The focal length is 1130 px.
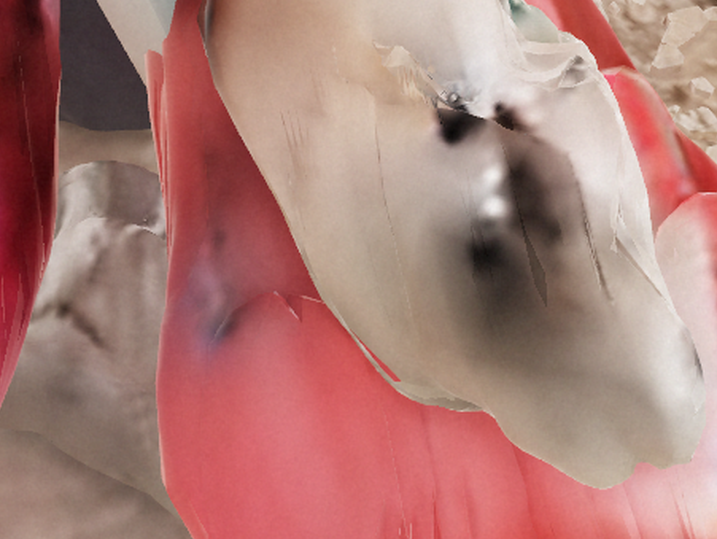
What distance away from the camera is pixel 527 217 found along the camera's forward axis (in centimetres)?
33.6

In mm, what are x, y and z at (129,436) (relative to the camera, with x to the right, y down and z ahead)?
(-91, 66, 452)

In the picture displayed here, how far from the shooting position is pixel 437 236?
33.2cm

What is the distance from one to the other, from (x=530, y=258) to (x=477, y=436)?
0.069 m

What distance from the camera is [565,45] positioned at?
1.135 feet

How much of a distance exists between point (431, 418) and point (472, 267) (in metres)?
0.057

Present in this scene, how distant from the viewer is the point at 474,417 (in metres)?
0.369

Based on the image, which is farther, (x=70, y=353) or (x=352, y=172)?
(x=70, y=353)

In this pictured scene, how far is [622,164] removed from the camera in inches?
12.74

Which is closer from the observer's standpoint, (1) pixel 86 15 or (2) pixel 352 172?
(2) pixel 352 172

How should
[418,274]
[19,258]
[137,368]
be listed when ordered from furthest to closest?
[137,368] → [19,258] → [418,274]

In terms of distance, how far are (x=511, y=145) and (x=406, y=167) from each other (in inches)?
1.25

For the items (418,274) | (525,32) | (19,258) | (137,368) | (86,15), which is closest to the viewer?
(418,274)

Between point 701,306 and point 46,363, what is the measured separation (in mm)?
259

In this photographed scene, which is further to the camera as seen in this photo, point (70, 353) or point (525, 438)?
point (70, 353)

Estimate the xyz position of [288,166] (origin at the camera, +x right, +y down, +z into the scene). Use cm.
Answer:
(-2.1, -3.1, 34.0)

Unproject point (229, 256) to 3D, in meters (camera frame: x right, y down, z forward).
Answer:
(-0.040, -0.004, 0.358)

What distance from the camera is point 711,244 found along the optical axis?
350 millimetres

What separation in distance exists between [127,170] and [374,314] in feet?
0.604

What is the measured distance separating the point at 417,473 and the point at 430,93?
0.390 feet

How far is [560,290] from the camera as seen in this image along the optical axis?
0.337 metres

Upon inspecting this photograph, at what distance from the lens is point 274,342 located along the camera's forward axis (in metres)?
0.339

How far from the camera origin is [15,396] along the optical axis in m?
0.467
